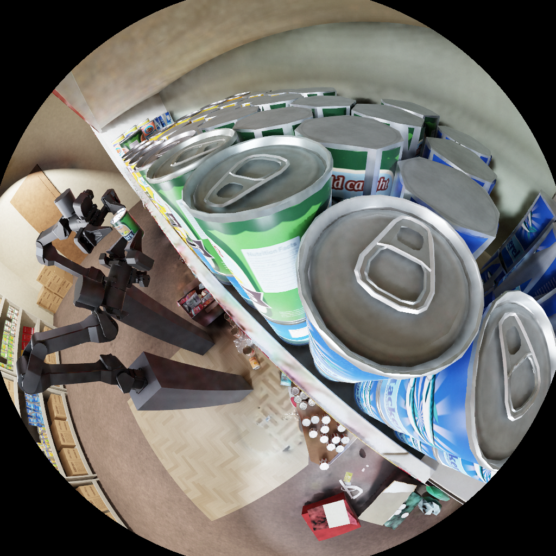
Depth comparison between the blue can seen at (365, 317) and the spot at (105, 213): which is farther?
Given the blue can seen at (365, 317) and the spot at (105, 213), the farther one from the lens is the spot at (105, 213).
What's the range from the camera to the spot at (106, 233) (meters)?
The spot at (106, 233) lies at roughly 0.353m from the camera.
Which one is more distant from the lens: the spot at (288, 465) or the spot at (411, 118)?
Between the spot at (288, 465) and the spot at (411, 118), the object deeper in the scene is the spot at (288, 465).
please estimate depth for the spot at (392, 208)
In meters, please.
Seen from the camera, the spot at (392, 208) lies at a depth of 0.056m.
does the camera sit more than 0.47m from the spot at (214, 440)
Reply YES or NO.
YES
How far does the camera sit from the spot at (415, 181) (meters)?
Relative to the camera, the spot at (415, 181) sits at a depth of 0.060m.
